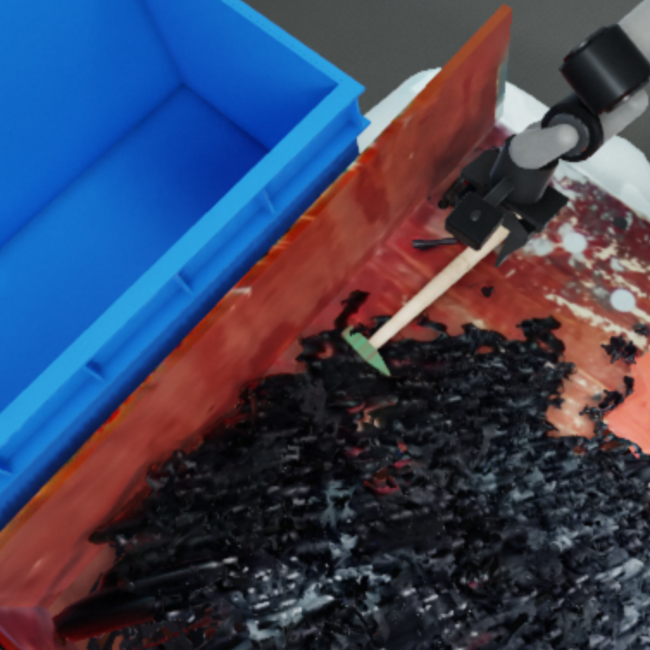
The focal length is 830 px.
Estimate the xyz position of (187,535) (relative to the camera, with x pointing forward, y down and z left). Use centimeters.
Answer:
(87.9, 21.3, 14.0)

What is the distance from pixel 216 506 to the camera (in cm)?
87.8

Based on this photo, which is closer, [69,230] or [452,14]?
[69,230]

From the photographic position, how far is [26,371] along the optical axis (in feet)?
3.539

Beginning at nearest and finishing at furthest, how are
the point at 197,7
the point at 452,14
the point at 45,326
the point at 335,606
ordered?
the point at 335,606 < the point at 197,7 < the point at 45,326 < the point at 452,14

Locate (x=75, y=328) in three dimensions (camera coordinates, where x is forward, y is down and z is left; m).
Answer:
(1.088, 0.003, 0.323)

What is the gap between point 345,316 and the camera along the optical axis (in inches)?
39.08

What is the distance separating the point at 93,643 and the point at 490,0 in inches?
67.26

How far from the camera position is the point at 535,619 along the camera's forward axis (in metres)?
0.822

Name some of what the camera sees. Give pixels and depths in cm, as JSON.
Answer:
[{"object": "hammer", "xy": [362, 345], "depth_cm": 96.0}]

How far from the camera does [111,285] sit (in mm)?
1101

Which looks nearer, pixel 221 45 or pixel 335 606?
pixel 335 606

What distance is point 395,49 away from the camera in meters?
1.987

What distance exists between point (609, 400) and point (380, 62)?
130.3cm

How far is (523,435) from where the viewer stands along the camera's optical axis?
90.8cm

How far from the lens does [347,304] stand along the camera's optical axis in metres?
0.986

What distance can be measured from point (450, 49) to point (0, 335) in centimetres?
132.2

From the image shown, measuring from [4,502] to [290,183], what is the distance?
15.87 inches
